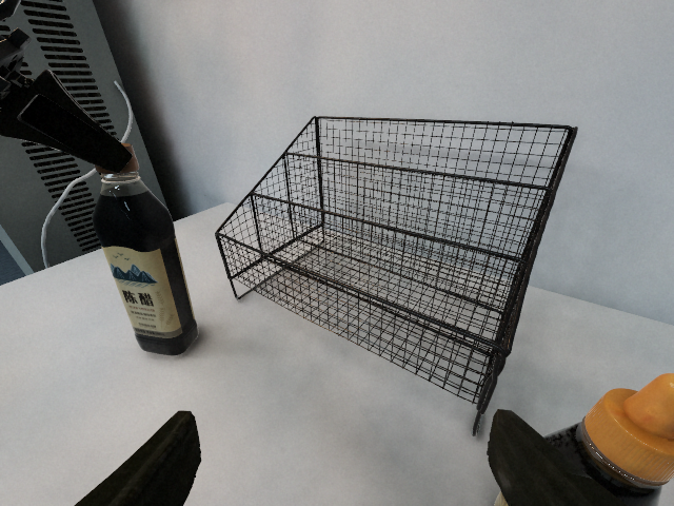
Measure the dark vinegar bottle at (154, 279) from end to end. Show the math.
Physical size: about 21.4 cm
Edges: (114, 173), (182, 353)
Size in the image = sqrt((182 - 114)^2 + (353 - 173)^2) = 192 px
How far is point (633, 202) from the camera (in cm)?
33.7
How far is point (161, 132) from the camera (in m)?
0.867
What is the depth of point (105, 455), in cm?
25.9
